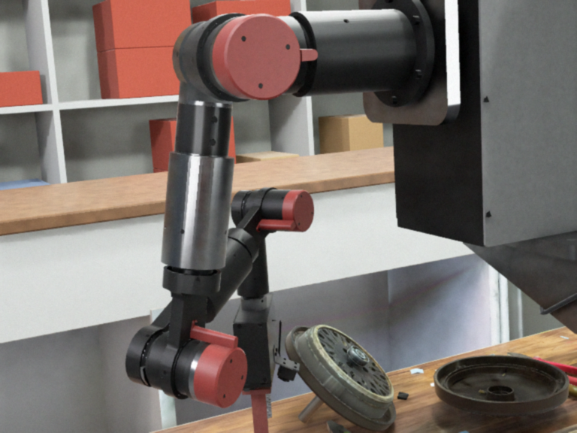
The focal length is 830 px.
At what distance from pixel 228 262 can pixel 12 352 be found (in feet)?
2.58

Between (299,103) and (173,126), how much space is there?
0.50 meters

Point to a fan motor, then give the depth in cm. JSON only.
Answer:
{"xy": [322, 368], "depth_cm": 120.9}

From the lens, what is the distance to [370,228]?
1496mm

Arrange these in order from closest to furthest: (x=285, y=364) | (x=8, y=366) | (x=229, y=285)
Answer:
(x=229, y=285) → (x=285, y=364) → (x=8, y=366)

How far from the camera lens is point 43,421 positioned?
162.2 centimetres

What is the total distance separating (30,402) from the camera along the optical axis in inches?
63.23

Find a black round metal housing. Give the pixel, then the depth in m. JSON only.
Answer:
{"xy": [496, 376], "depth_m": 1.370}

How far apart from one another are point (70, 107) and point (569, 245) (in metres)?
2.07

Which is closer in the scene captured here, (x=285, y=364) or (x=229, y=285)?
(x=229, y=285)

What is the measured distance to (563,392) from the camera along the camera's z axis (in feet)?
4.02

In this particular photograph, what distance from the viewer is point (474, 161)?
33.15 inches

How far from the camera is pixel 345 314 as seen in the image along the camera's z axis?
191.2 cm

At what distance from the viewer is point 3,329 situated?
4.016 feet

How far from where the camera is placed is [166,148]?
2.89m

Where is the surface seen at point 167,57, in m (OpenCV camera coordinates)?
(-0.405, -0.533, 2.788)

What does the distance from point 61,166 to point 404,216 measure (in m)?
1.88

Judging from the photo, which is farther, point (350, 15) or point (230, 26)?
point (350, 15)

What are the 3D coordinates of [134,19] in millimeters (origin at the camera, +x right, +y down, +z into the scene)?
(-503, -644, 2722)
